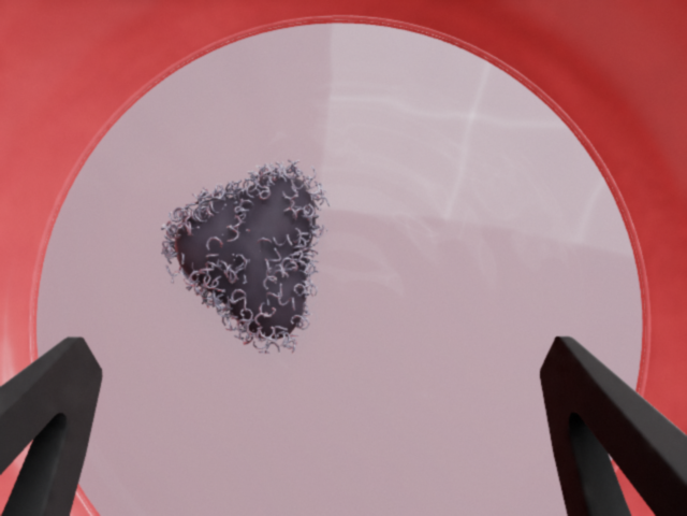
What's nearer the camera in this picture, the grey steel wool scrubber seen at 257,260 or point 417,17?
The grey steel wool scrubber seen at 257,260
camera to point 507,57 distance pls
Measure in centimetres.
Approximately 22.3cm
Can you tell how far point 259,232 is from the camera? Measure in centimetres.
Approximately 19.8cm
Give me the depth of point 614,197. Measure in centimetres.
Approximately 21.6cm
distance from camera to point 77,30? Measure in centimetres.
Approximately 19.8cm
